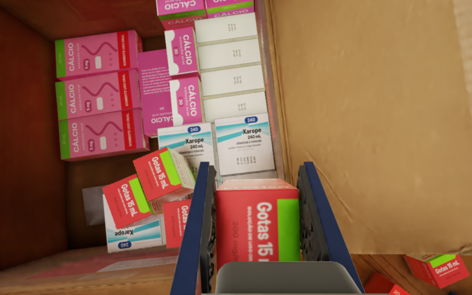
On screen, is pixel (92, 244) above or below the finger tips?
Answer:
Below.
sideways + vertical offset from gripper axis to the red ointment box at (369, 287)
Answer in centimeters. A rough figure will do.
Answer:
Right by 17 centimeters; down by 34 centimeters.
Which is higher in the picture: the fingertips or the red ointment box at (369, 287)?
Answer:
The fingertips.
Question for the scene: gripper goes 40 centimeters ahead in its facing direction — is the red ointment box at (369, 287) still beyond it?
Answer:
No.
